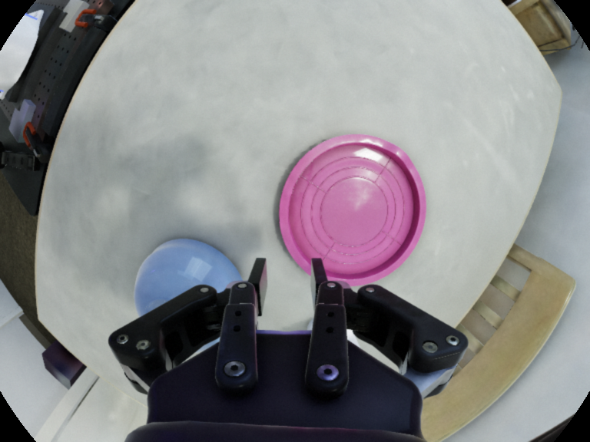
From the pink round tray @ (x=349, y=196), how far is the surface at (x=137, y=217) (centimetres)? 26.9
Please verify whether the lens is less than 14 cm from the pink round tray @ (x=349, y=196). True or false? False
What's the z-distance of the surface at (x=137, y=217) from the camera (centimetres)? 25.8
